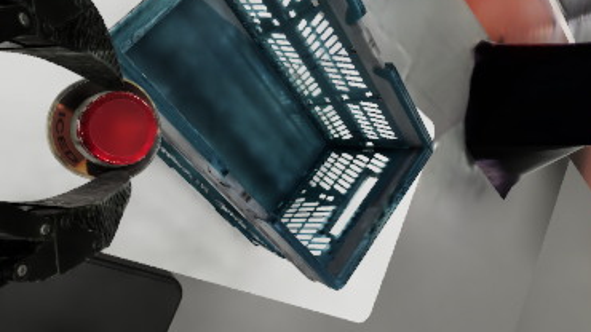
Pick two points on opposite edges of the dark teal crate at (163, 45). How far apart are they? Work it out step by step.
True size ~ 37.7 cm
Edges: (163, 160), (380, 50)
Apparent size = sqrt((380 - 163)**2 + (160 - 50)**2) = 243 px
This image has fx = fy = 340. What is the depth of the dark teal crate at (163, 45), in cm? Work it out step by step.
Depth = focal length * true size / apparent size = 340 * 37.7 / 243 = 52.7 cm
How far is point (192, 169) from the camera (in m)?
0.491
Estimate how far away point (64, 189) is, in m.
0.514
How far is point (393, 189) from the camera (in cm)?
55.1
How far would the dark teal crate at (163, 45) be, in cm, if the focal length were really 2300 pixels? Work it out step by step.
Depth = focal length * true size / apparent size = 2300 * 37.7 / 243 = 356.8 cm
